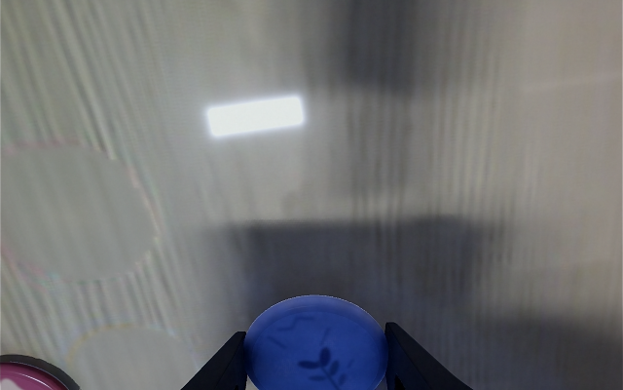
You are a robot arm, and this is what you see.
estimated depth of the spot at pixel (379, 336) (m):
0.098
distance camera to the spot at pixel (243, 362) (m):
0.102
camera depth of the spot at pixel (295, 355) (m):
0.100
